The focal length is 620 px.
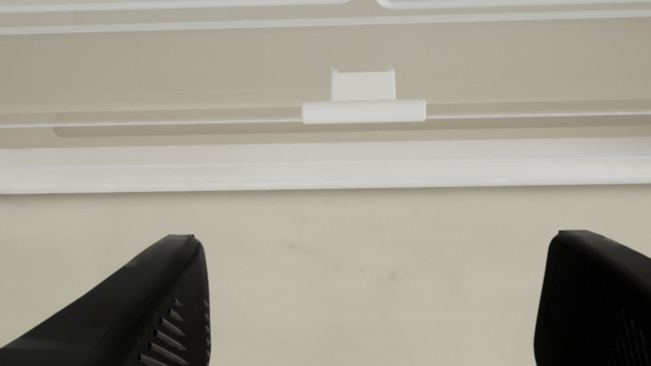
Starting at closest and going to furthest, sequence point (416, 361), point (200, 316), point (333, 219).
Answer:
point (200, 316) → point (416, 361) → point (333, 219)

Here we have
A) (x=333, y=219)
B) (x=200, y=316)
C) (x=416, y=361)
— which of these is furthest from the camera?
(x=333, y=219)

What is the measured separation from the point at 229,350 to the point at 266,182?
0.067 metres

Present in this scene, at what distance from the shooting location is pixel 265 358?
234 millimetres

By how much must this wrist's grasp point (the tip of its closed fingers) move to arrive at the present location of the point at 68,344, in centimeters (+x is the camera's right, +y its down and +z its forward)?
(-2.9, -0.1, -3.7)

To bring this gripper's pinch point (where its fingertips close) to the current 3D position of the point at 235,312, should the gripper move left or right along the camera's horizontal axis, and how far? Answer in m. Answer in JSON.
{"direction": "left", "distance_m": 0.042}

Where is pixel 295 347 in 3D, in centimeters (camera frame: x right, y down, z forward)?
(-1.1, 6.2, 23.5)

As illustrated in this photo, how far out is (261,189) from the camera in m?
0.256

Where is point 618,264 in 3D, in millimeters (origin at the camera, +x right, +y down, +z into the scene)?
(33, 9, 70)

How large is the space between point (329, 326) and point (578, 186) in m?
0.115

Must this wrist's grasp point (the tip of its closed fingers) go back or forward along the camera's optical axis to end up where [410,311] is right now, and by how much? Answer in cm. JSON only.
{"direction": "forward", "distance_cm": 14.7}

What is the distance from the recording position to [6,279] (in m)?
0.250

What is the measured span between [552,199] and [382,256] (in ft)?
0.239

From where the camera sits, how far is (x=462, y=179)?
24.6 centimetres

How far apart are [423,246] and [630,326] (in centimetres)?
18.2

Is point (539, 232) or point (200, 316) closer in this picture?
point (200, 316)

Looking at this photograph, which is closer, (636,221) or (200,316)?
(200,316)

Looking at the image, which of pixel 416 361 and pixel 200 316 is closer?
pixel 200 316

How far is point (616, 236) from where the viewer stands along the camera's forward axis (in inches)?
9.62

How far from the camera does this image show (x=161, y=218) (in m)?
0.257

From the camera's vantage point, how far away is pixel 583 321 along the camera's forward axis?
2.95 inches

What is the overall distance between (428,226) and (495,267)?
30 millimetres

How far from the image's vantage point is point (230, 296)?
24.3 centimetres

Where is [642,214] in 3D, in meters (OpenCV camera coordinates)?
(0.126, 0.012, 0.247)

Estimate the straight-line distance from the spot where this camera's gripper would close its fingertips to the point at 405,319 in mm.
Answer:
153

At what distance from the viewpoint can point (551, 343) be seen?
85mm

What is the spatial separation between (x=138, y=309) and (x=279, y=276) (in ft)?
0.609
